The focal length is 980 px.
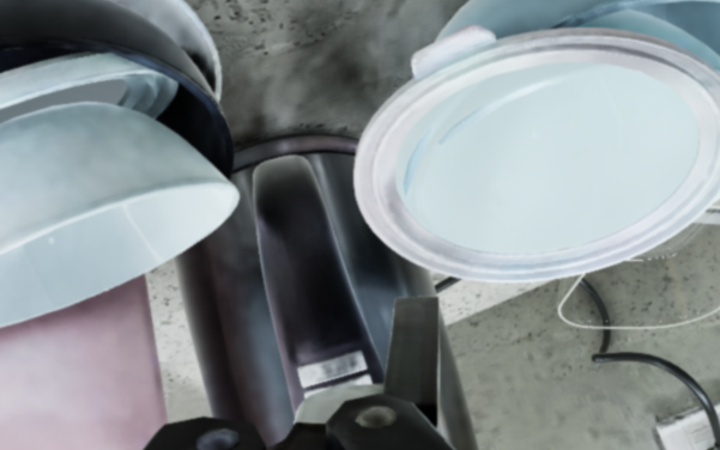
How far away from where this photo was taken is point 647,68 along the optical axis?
423mm

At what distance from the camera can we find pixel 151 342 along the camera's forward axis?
546 mm

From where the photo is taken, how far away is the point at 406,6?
0.524 metres

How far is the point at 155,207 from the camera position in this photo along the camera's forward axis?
19.76 inches

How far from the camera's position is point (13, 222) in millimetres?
376

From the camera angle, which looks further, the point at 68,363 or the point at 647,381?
the point at 647,381

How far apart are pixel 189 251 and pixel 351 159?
0.357ft

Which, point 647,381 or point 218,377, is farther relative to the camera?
point 647,381

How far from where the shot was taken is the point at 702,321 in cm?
76.3

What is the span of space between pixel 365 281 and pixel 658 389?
0.327m

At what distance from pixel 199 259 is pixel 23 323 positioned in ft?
0.340

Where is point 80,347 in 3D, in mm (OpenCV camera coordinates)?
(-144, 64, 520)

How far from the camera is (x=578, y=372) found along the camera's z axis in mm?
781

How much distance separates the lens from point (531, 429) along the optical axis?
2.541 ft

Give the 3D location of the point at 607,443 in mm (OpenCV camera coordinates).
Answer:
(190, 167, 747)

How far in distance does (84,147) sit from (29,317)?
0.450 ft
